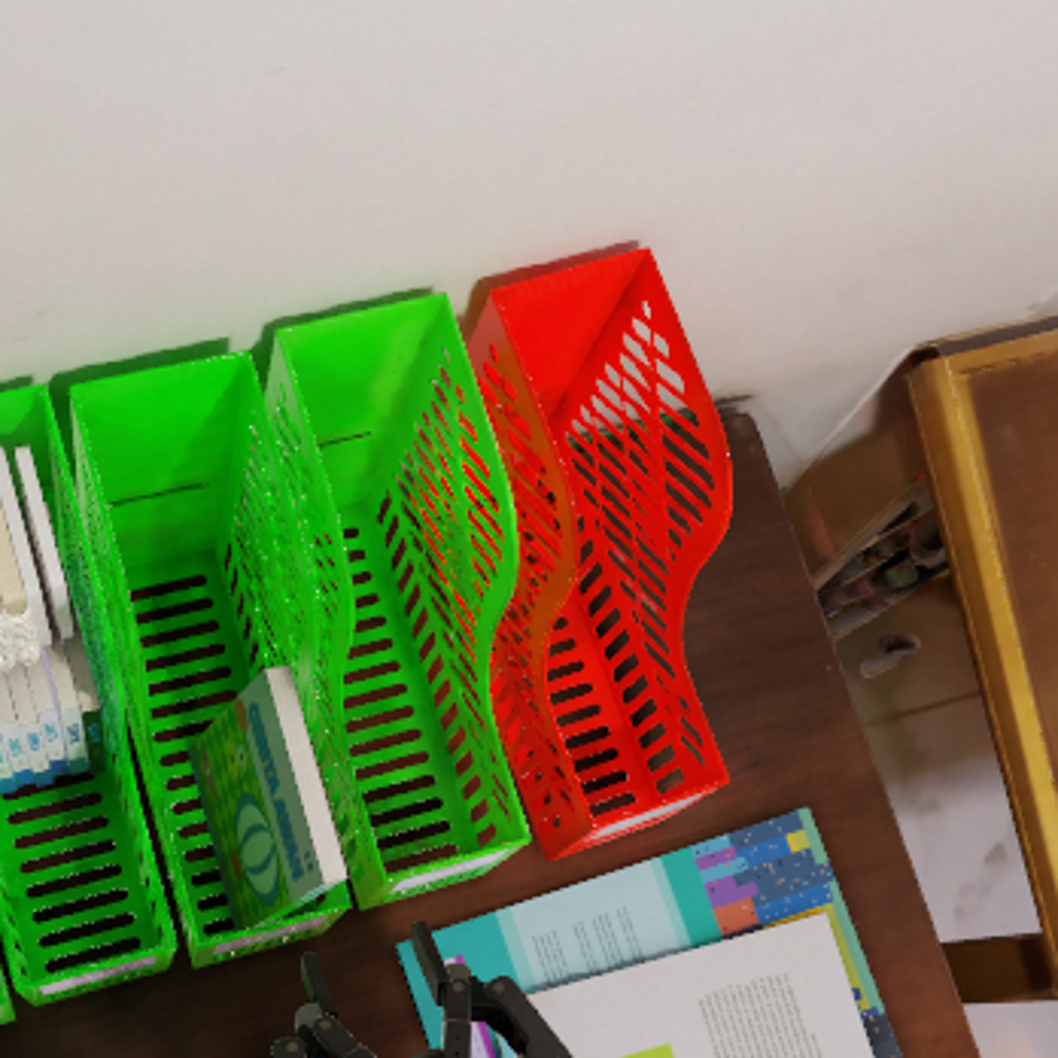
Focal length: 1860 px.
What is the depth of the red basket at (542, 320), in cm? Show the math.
Actual size ≈ 29.7 cm
Edges: (588, 264), (628, 832)
Apparent size = √((628 − 588)² + (832 − 264)²) = 569 px
Distance = focal length × actual size ÷ apparent size = 1860 × 29.7 ÷ 569 = 97.1 cm
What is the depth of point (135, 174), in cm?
68.9
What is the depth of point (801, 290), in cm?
104.6
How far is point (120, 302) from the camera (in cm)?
79.0
